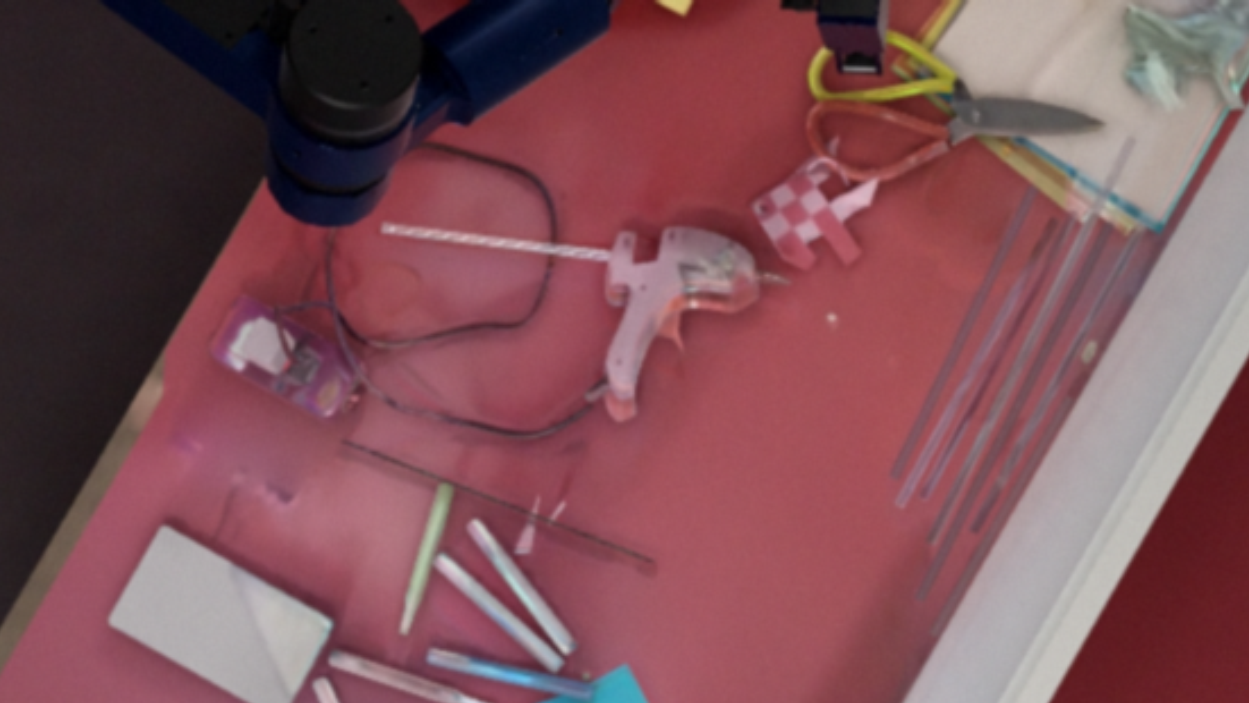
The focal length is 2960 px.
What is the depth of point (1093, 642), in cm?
210.1
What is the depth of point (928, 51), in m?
2.14
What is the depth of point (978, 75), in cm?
213.2
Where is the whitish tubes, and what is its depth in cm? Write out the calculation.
Pixel: (479, 529)
Edges: (470, 521), (571, 650)
Span in pixels = √((571 − 470)² + (650 − 521)²) = 164 px
True span ≈ 11.8 cm
Depth = focal length × true span ÷ span in pixels = 2960 × 11.8 ÷ 164 = 213.0 cm
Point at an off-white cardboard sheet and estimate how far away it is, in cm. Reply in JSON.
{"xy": [1061, 69], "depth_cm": 212.8}
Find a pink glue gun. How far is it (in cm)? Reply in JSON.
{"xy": [633, 266], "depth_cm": 212.5}
